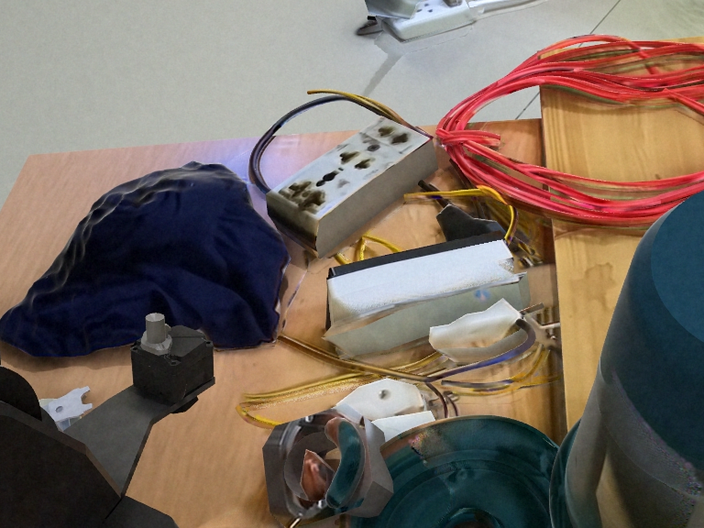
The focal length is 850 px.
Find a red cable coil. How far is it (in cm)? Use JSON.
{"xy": [473, 147], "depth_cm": 59.1}
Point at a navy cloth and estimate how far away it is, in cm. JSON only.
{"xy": [127, 248], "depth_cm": 51.5}
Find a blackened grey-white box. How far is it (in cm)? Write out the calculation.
Pixel: (302, 209)
Opposite edges: (283, 233), (417, 132)
Size in the image = sqrt((417 - 283)^2 + (233 - 132)^2) = 168 px
Actual size ≈ 11.6 cm
Distance = focal length * actual size / size in the image = 850 * 11.6 / 168 = 58.7 cm
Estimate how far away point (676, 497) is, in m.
0.297
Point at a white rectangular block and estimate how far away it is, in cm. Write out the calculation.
Pixel: (475, 264)
Opposite edges: (326, 316), (514, 272)
Size in the image = sqrt((514 - 326)^2 + (316 - 272)^2) = 193 px
Actual size ≈ 11.2 cm
Distance = focal length * actual size / size in the image = 850 * 11.2 / 193 = 49.3 cm
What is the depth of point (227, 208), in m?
0.539
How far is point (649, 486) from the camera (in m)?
0.302
